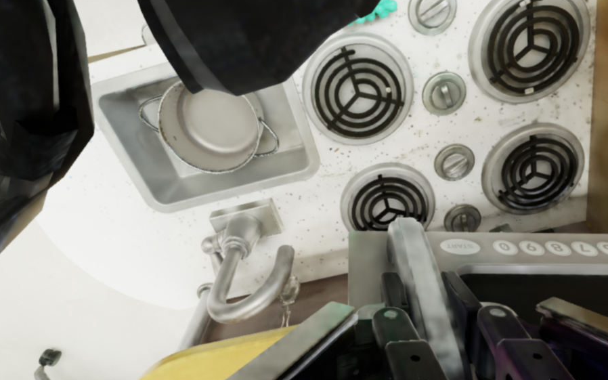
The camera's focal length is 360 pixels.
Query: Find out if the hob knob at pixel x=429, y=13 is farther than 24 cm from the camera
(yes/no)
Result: Yes
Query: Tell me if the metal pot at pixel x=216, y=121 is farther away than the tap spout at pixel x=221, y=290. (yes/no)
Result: Yes
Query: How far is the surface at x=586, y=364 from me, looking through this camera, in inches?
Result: 3.8 in
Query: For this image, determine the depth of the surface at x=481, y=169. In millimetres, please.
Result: 460 mm
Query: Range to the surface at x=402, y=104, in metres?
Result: 0.415 m
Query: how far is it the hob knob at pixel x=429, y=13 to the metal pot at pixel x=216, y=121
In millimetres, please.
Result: 323 mm
